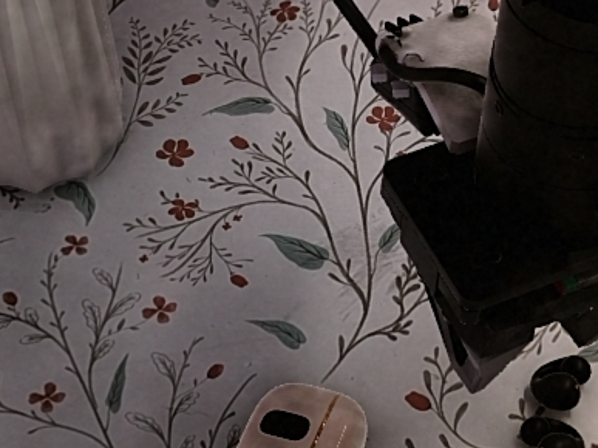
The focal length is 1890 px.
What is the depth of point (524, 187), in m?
0.593
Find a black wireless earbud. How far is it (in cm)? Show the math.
Position in the image: (561, 385)
Edge pixels: (547, 408), (570, 355)
Size in pixels = √((570 - 547)² + (408 - 355)²) = 58 px
Physical size ≈ 2.4 cm
Distance from the camera = focal length × physical size / size in pixels = 1890 × 2.4 / 58 = 78.2 cm
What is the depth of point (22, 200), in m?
0.840
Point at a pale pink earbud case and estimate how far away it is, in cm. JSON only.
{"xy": [289, 428], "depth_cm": 72.6}
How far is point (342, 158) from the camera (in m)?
0.849
